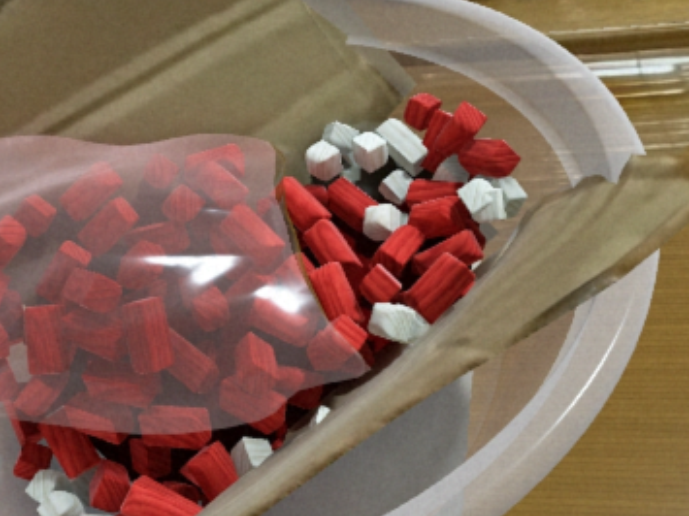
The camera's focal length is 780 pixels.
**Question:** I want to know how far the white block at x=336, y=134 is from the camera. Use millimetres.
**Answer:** 212 millimetres

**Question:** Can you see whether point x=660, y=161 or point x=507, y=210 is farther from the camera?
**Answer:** Point x=507, y=210

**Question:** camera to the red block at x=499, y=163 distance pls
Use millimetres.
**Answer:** 191 millimetres

